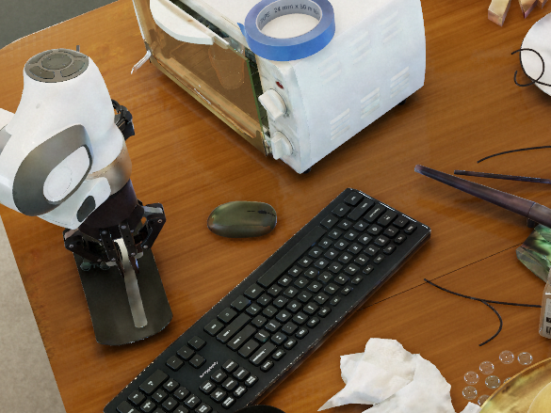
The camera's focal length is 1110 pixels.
**Question:** Ignore everything else; how wide is the dark computer mouse, in m? Leave out the unit.
**Answer:** 0.05

**Question:** From where this photo was taken, how far away is the dark computer mouse, in m? Leave out the unit.
**Answer:** 1.46

**Question:** Find the distance between the blue tape roll and the camera. Answer in m. Leave out the unit.
**Answer:** 1.36

**Question:** I'd like to know the distance between the black keyboard at 266,320 and the long dark rod at 499,200. Answer in m. Leave out the unit.
**Answer:** 0.33

**Question:** I want to know how far the blue tape roll at 309,44 is from the dark computer mouse at 236,219. Answer in m. Leave out the unit.
**Answer:** 0.25

**Question:** What is the longest measurement of the dark computer mouse, in m? Leave out the unit.
**Answer:** 0.09

